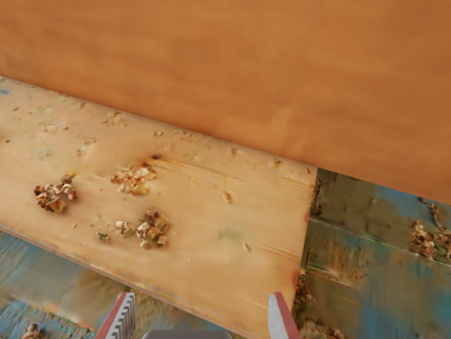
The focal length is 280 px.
The distance from the camera to the point at (233, 53) comes out to 291 millimeters.
Before approaching the point at (233, 53), the arm must first move 25 millimeters right and 160 millimeters up.
The left/right displacement of the point at (313, 145) relative to the tool tip is 127 millimeters right.
The point at (425, 59) appears at a camera distance of 230 millimeters.
Horizontally, the point at (425, 59) is offset from the gripper to the right.
Depth-wise, along the approach, the point at (313, 145) lies in front of the fingers by 206 millimeters.
